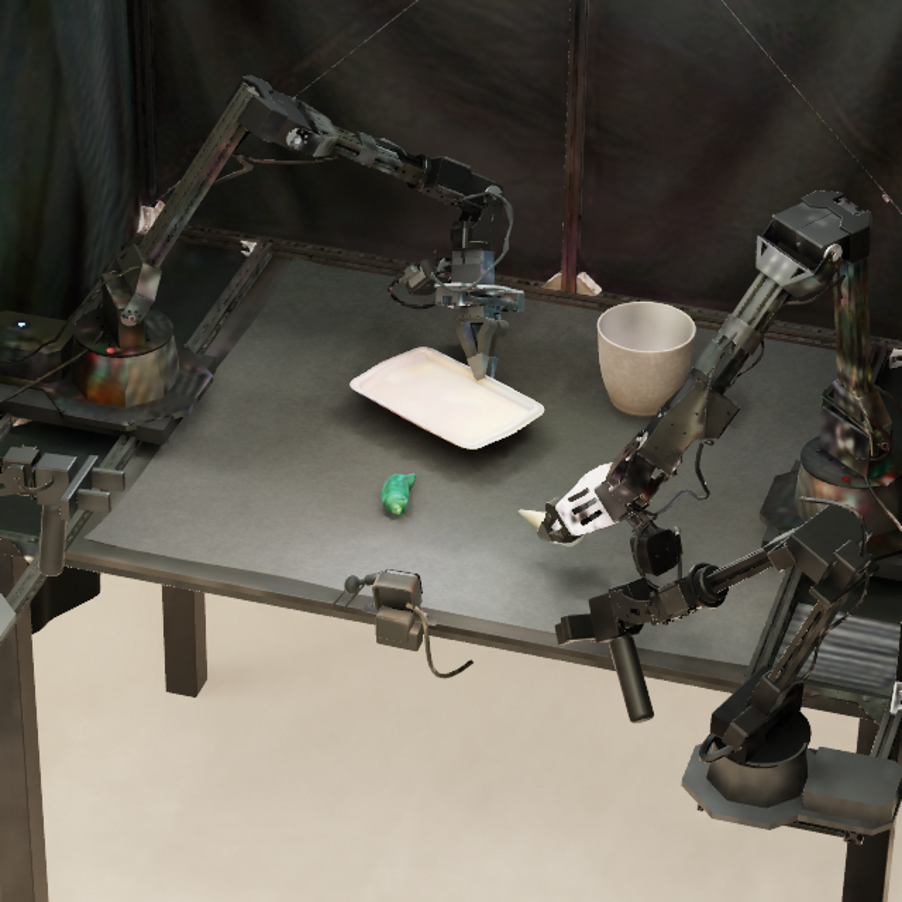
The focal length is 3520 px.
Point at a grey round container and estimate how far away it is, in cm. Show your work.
Location: (632, 362)
Edges: (646, 301), (646, 416)
Apparent size = 416 - 301 = 115 px
True size ≈ 15.1 cm
Depth = focal length * true size / apparent size = 3520 * 15.1 / 115 = 462.2 cm
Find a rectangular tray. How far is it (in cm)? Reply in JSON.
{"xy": [433, 379], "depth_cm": 447.7}
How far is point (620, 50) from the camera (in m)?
4.525
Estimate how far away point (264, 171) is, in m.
4.784
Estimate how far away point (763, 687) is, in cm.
373.7
